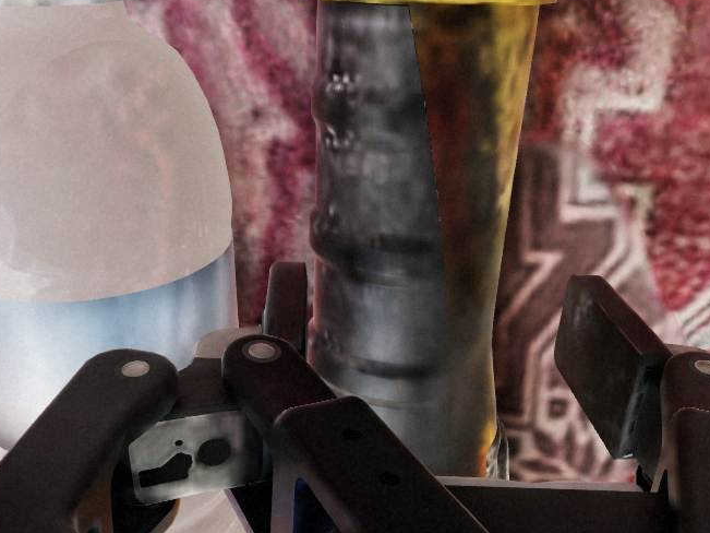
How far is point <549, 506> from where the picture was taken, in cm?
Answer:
9.4
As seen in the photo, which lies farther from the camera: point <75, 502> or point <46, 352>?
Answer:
point <46, 352>
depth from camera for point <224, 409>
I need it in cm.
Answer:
11.4
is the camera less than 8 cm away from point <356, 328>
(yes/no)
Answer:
no
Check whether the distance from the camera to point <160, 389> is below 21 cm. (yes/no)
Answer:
yes
